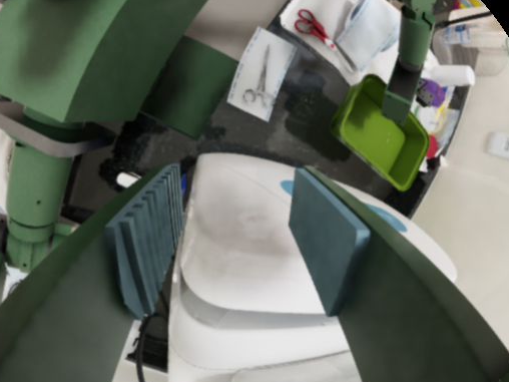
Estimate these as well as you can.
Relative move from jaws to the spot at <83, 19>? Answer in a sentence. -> Expressed in the hand's own frame, the displacement to the spot at <83, 19> is 0.119 m left, 0.124 m up and 0.092 m forward.
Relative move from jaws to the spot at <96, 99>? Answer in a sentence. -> Expressed in the hand's own frame, the displacement to the spot at <96, 99> is 0.130 m left, 0.053 m up and 0.131 m forward.
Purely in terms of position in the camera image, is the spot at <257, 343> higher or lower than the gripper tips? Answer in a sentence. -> In the camera image, the spot at <257, 343> appears lower than the gripper tips.
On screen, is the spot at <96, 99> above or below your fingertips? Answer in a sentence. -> The spot at <96, 99> appears above the fingertips in the photo.
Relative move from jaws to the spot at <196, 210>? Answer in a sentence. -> Expressed in the hand's own frame, the displacement to the spot at <196, 210> is 0.027 m left, 0.041 m down and 0.079 m forward.
